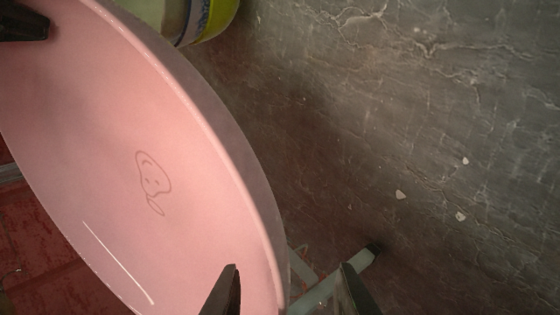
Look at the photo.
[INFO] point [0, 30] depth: 147 mm
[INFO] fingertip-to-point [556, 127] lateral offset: Right by 152 mm
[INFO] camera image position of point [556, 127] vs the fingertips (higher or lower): Higher
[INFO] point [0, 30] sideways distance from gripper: Left by 119 mm
